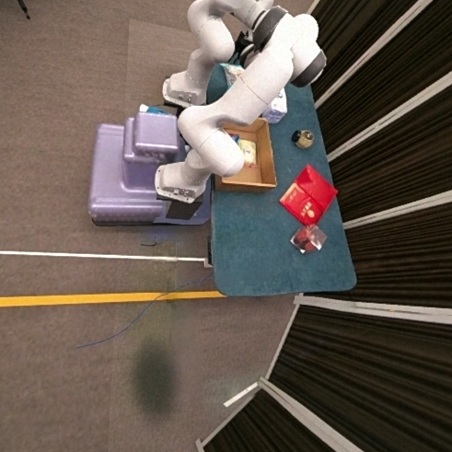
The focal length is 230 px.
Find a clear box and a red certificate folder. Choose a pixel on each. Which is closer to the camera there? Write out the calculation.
Clear box: at (314, 239), depth: about 100.2 cm
Red certificate folder: at (297, 201), depth: about 117.4 cm
Depths: 100.2 < 117.4
Closer to the camera: clear box
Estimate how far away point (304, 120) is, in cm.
139.3
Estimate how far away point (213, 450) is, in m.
1.226
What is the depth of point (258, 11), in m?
1.050
